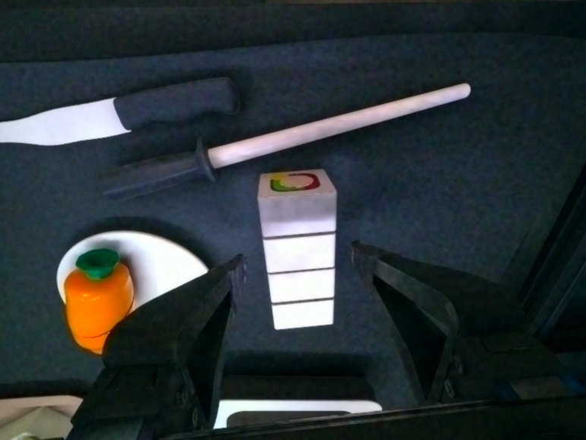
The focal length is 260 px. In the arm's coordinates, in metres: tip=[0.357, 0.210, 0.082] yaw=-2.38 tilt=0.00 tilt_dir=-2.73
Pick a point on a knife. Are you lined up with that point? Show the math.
Knife: pixel (168, 100)
Going straight down, the gripper lands at: (297, 241)
Gap right in the image ≈ -0.056 m
Gap up in the image ≈ 0.084 m
Image right, in the arm's axes = (cos(yaw), sin(yaw)) = (cos(-2.38), sin(-2.38)) = (-0.724, -0.690)
Image up, in the arm's axes = (-sin(yaw), cos(yaw)) = (0.690, -0.724)
Move = gap right × image right + gap up × image up = -0.056 × (-0.724, -0.690) + 0.084 × (0.690, -0.724) = (0.099, -0.022) m
Goal = tip + move = (0.357, 0.210) + (0.099, -0.022) = (0.456, 0.188) m
Length of the move = √(0.099² + (-0.022)²) = 0.101 m
Lined up (within 0.02 m)? 0.101 ≥ 0.02, so no
